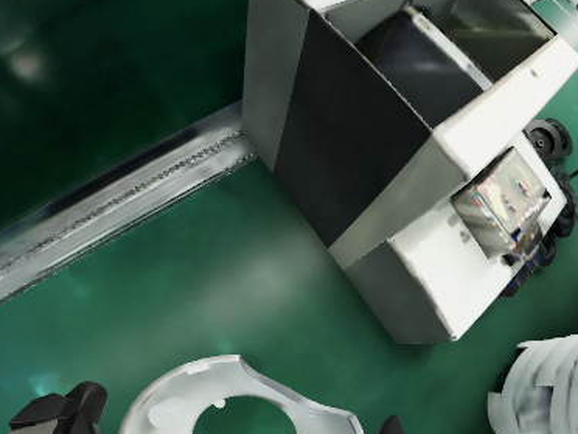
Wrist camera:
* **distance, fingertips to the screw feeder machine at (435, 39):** 17 centimetres.
